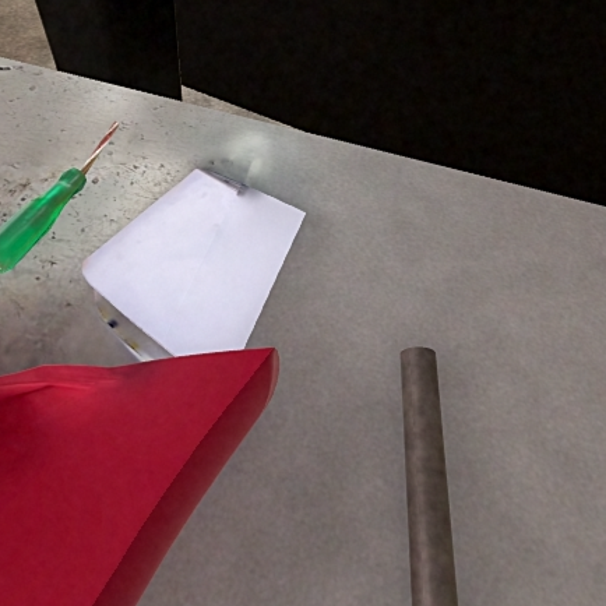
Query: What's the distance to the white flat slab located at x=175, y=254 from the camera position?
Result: about 0.33 m
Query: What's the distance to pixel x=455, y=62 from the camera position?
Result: about 1.43 m
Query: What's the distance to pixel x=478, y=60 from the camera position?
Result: about 1.41 m
